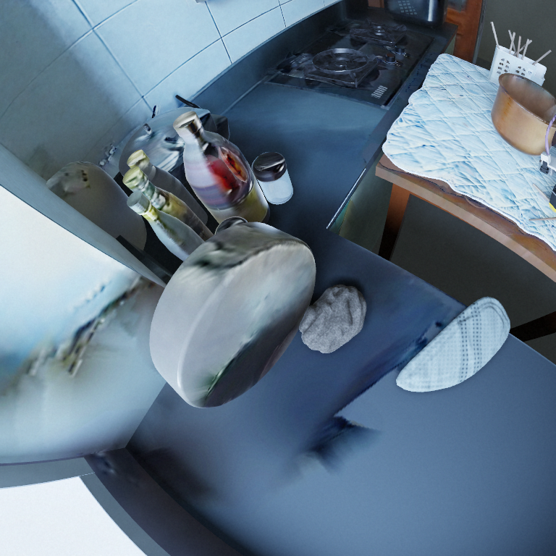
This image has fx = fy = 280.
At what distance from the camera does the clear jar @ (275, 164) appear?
517 mm.
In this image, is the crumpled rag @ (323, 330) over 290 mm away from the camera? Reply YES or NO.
YES.
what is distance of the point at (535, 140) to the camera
415 mm.
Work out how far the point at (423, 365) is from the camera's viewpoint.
423 mm.
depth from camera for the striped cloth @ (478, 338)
407 mm.
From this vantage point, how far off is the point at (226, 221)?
496 mm.
